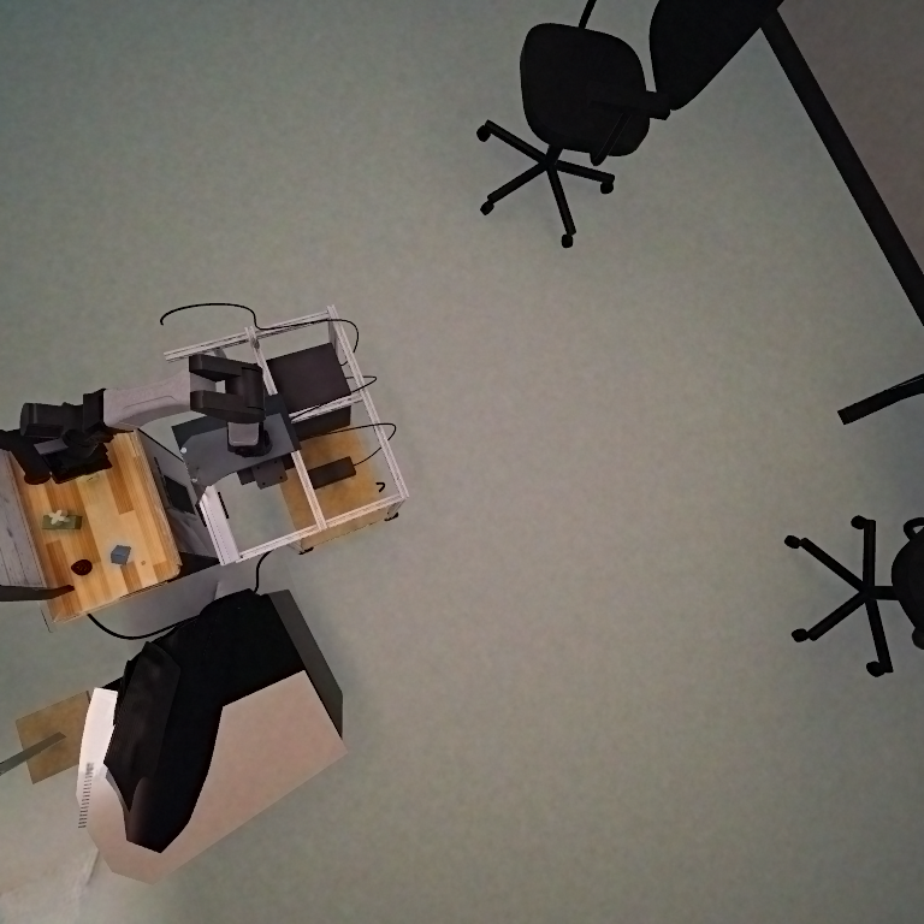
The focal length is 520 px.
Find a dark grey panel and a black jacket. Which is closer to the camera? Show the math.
Dark grey panel: pixel (167, 489), depth ≈ 130.2 cm
Black jacket: pixel (155, 702), depth ≈ 109.2 cm
Depths: 109.2 < 130.2
Closer to the camera: black jacket
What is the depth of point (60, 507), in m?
1.123
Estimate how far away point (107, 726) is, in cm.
109.7
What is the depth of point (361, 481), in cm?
164.2
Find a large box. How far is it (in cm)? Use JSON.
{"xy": [270, 703], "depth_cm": 117.2}
